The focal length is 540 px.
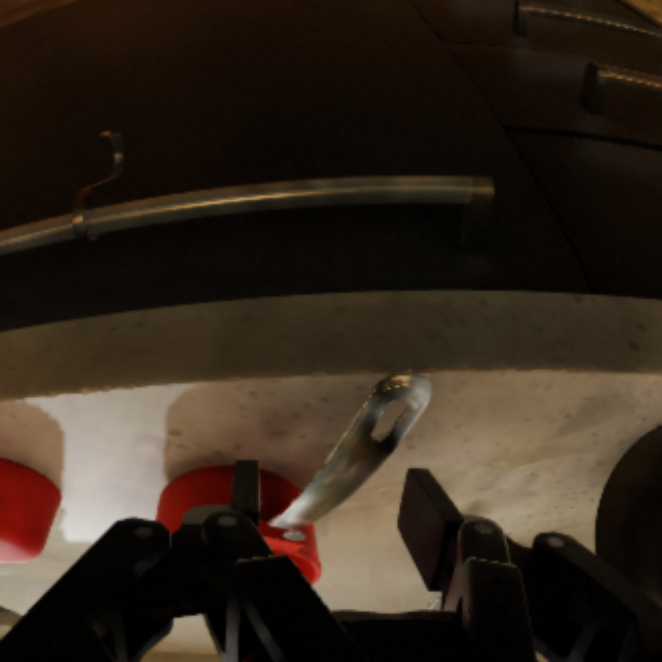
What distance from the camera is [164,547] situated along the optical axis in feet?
0.334

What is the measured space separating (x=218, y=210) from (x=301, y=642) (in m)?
0.167

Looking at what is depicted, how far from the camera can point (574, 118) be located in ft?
1.053

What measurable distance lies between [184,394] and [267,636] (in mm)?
106

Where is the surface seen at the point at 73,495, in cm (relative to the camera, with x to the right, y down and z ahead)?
(-12.0, 7.4, 22.5)

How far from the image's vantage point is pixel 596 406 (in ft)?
0.591

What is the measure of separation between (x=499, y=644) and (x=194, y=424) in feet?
0.440

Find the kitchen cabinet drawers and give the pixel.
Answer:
(505,85)

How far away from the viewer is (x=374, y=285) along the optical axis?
0.211 meters

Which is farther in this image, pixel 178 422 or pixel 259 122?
pixel 259 122

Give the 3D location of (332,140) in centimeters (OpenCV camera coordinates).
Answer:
(0.3, -10.5, 28.8)

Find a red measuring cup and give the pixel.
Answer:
(348,461)

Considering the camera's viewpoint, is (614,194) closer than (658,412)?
No

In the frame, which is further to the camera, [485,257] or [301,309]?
[485,257]

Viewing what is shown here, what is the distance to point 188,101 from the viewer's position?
34.0cm

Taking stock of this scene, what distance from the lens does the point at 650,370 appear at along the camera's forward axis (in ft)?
0.543

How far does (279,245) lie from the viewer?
22.9 cm

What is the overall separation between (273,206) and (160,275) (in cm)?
5.7

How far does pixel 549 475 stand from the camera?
8.68 inches
